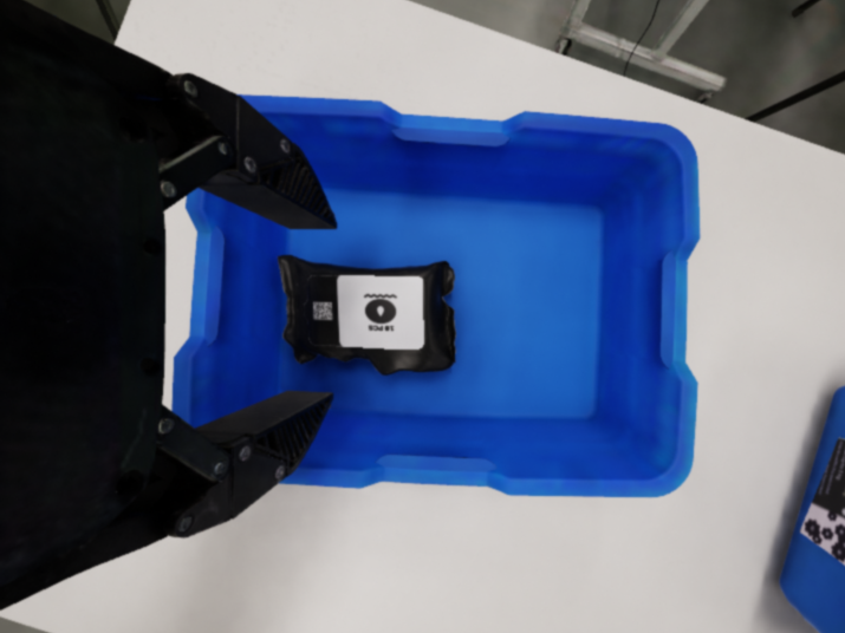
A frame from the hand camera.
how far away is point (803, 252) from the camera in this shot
29.3cm
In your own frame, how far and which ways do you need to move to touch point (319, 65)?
5.1cm to the left, 21.3cm up, 9.2cm forward
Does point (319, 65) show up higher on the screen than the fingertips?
yes
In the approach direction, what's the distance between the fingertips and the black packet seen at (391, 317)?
5.4cm
